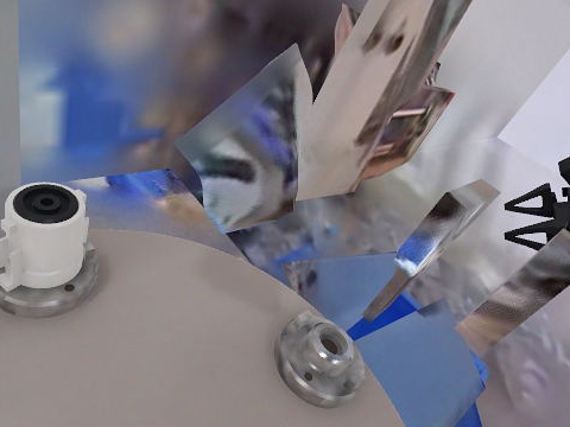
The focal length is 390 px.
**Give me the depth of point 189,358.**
It's about 211 millimetres away.

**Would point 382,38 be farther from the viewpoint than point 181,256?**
no

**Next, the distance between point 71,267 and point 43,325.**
Just about 33 millimetres.

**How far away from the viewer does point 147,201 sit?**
Its depth is about 483 millimetres.

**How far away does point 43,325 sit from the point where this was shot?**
Around 191 millimetres.

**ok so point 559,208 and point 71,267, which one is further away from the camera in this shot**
Point 559,208 lies farther out.

